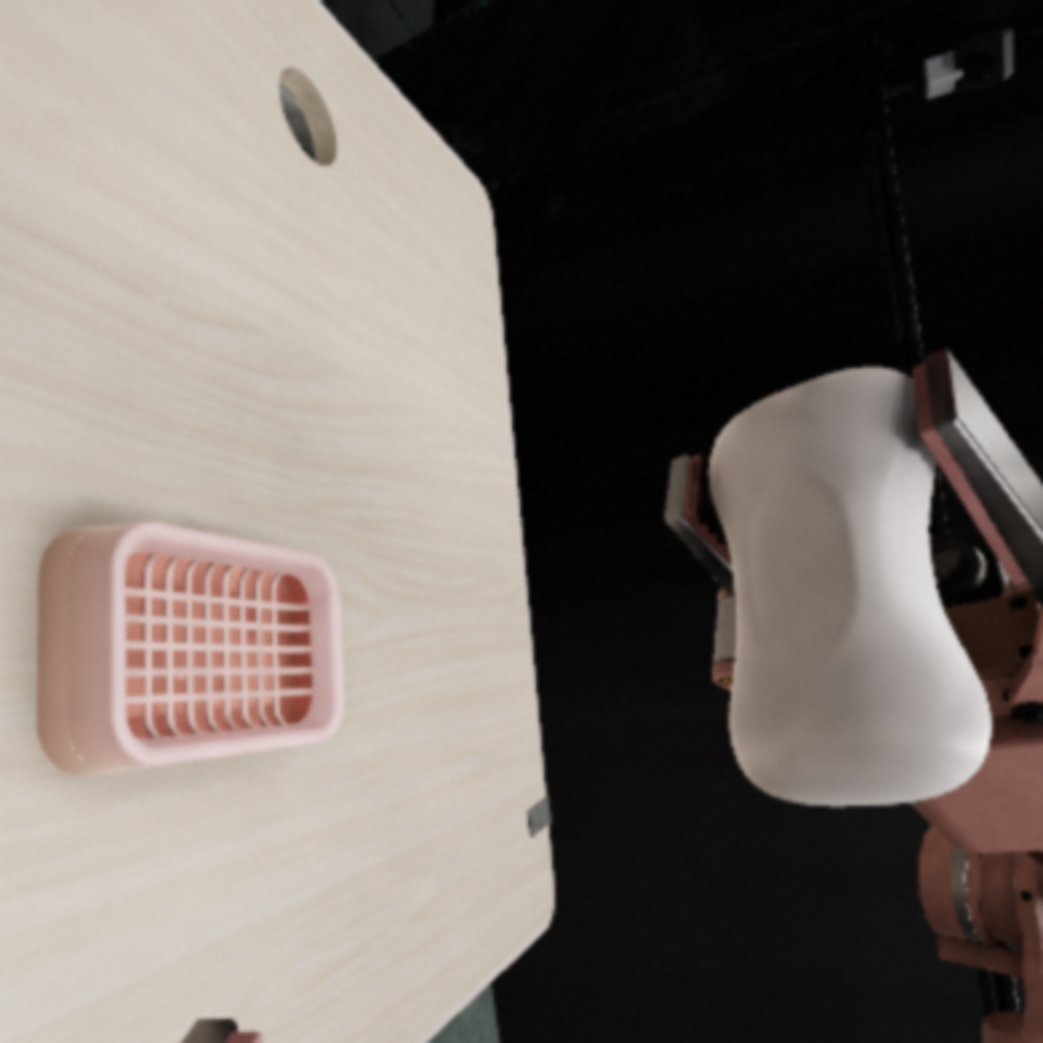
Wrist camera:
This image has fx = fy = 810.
The width of the pink soap dish at <196, 630> is 0.081 meters.
The depth of the pink soap dish at <196, 630> is 0.326 meters.
The longest visible dimension of the pink soap dish at <196, 630> is 0.123 meters.
